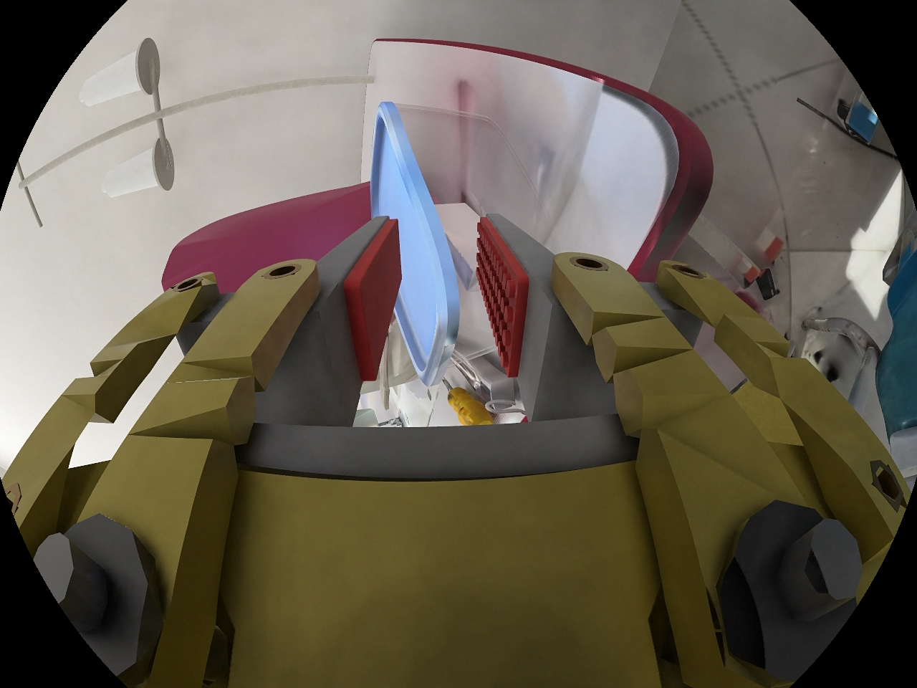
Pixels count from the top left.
Is the yellow stubby screwdriver at (467,416) to the gripper's left or to its right? Right.
Estimate how much forward motion is left before the fingertips draw level with the yellow stubby screwdriver at (467,416). I need it in mm. 91 millimeters.
If the gripper were to line up with the spot at pixel (285,231), would it shift left or right? Left.
